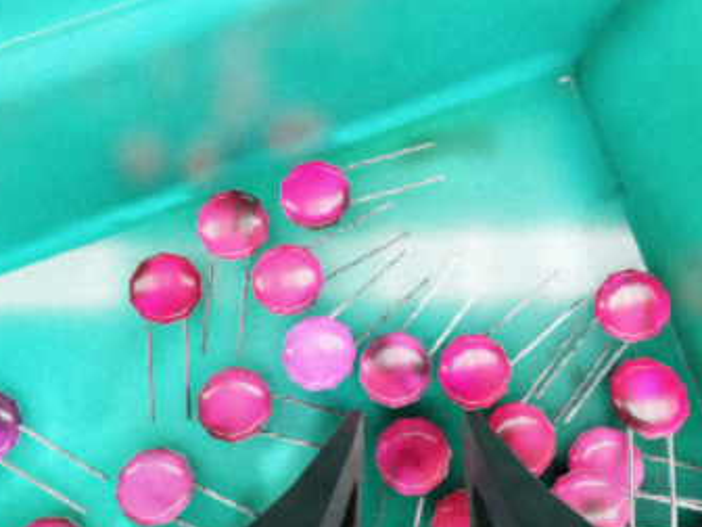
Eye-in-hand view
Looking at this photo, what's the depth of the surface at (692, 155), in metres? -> 0.092 m.
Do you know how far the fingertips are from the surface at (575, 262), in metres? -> 0.064 m.
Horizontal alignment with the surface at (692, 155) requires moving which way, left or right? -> Right.
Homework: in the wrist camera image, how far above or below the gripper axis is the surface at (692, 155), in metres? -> Up 0.067 m.
